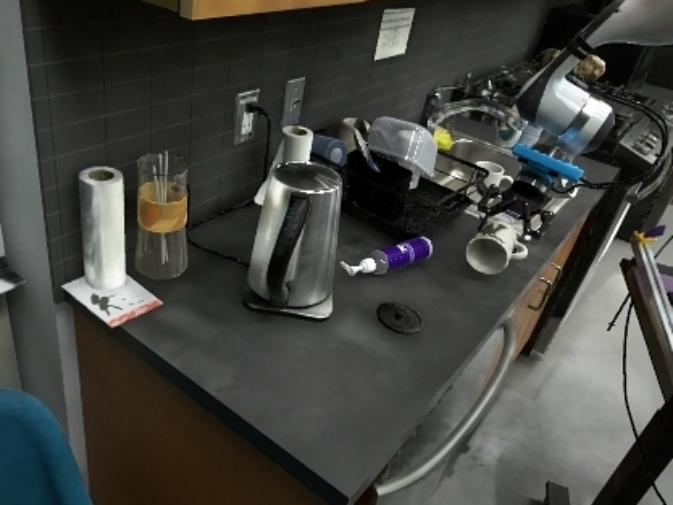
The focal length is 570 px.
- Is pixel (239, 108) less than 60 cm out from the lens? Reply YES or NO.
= NO.
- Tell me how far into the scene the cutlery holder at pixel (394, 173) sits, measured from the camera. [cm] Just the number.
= 127
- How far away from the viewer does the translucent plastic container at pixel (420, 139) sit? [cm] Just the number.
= 134
